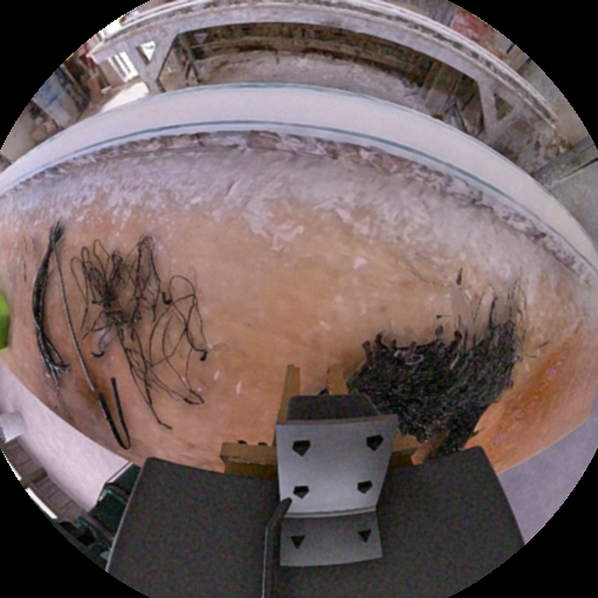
Relative to the camera, the long white board at <472, 158> sits at a depth of 0.217 metres.
The vector from the long white board at <472, 158> to the spot at pixel <313, 429> has a length of 0.374 metres.
Along the camera's viewing axis, the spot at pixel <169, 237> is 0.251 metres out.
Of the spot at pixel <249, 199> and the spot at pixel <313, 429>, the shallower in depth is the spot at pixel <313, 429>.
The estimated distance from the spot at pixel <133, 175> to the spot at pixel <442, 155> is 0.439 metres.
Measured from the camera, the spot at pixel <442, 155> is 0.213 metres away.
The distance between the lens and the spot at pixel <431, 250> is 0.260 metres.
